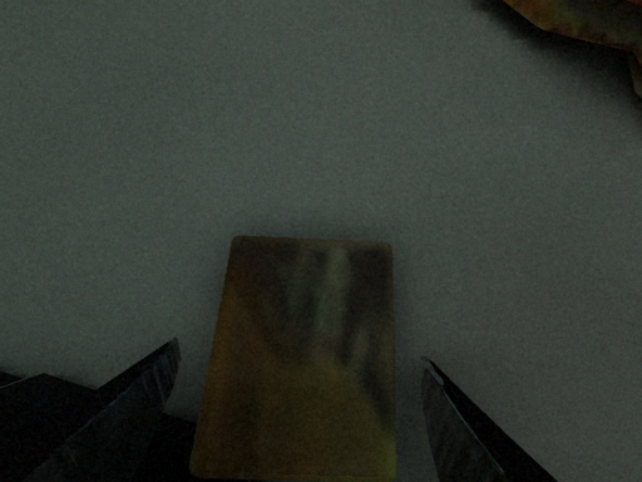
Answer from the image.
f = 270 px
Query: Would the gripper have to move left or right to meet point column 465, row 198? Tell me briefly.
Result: Right, as far as I can tell.
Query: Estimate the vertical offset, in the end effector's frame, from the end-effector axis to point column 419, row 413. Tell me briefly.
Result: It's 1.3 in down in the gripper's frame.
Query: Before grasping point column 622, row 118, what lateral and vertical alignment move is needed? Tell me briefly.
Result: You'd go 6.2 in to the right and 3.3 in up.
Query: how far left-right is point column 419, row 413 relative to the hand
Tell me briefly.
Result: 2.0 in to the right, approximately.
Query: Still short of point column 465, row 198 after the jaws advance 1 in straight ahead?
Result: yes
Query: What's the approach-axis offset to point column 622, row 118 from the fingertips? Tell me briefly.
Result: Around 3.1 in forward.
